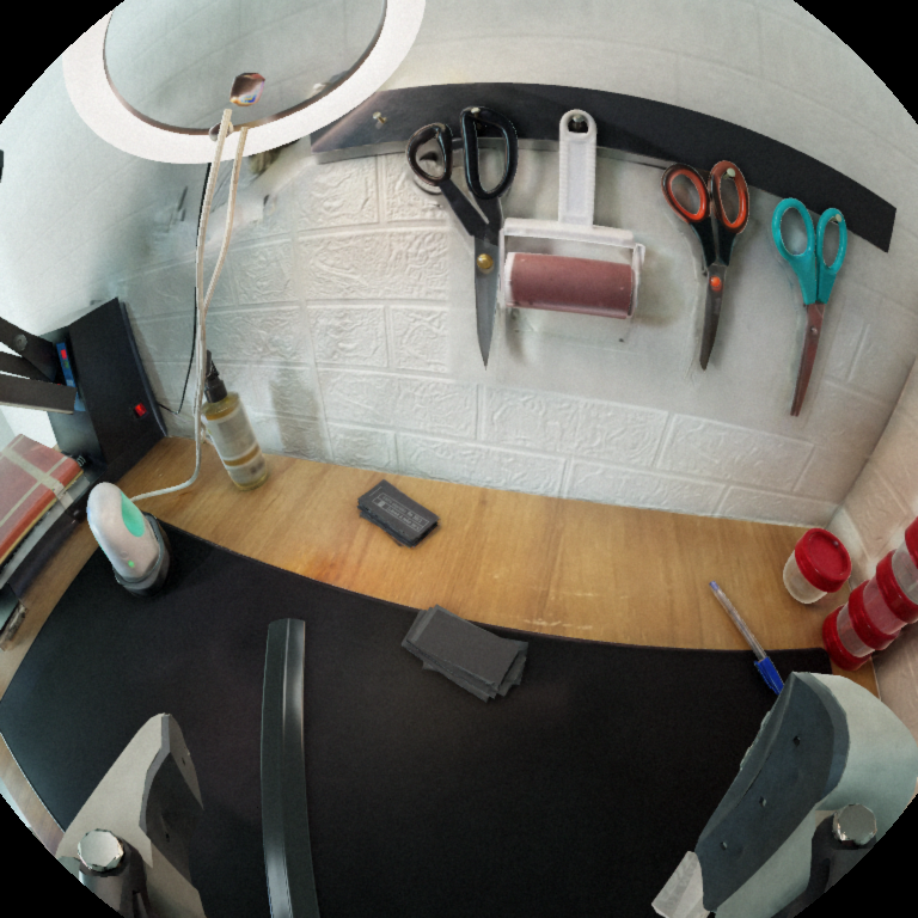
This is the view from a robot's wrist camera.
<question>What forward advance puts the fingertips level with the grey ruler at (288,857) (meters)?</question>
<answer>About 0.060 meters</answer>
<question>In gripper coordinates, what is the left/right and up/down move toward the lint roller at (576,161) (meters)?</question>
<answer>Right 0.086 meters, then up 0.272 meters</answer>
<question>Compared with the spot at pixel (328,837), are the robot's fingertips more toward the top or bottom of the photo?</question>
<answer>Top</answer>
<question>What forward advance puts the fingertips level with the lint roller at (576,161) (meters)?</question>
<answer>About 0.169 meters</answer>
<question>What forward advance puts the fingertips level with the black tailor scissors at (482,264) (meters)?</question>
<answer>About 0.231 meters</answer>
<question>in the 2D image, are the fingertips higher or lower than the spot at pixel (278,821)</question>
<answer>Higher</answer>
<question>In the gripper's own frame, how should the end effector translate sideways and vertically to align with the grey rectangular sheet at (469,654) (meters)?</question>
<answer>Right 0.007 meters, then down 0.111 meters</answer>
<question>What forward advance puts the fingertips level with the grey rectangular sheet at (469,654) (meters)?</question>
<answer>About 0.205 meters</answer>
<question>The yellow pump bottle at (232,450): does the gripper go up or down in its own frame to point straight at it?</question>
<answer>Up</answer>
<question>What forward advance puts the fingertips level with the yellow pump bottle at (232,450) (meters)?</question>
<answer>About 0.350 meters</answer>
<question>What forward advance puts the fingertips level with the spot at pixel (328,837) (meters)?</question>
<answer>About 0.081 meters</answer>
